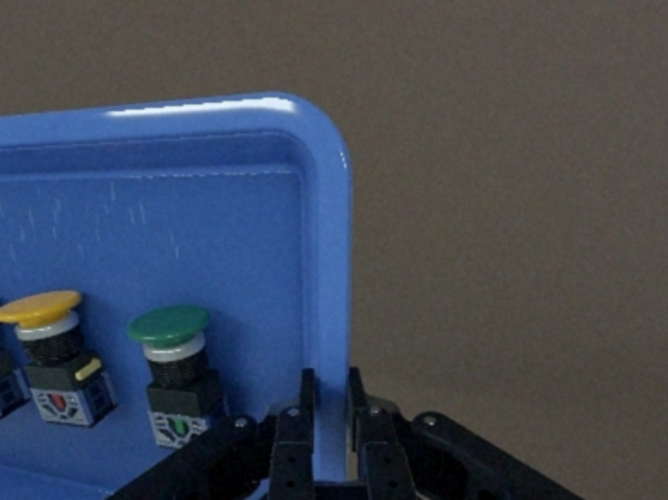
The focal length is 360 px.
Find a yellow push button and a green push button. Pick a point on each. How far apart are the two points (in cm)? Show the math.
Yellow push button: at (67, 384), depth ≈ 20.2 cm
Green push button: at (173, 420), depth ≈ 19.2 cm
Difference in the image plane ≈ 6.6 cm
Depth difference = 20.2 − 19.2 = 1.0 cm
Straight-line distance = √(difference in the image plane² + depth difference²) = √(6.6² + 1.0²) = 6.7 cm
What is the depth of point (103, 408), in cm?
22.1
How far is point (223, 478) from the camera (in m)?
0.13
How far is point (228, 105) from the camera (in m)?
0.14
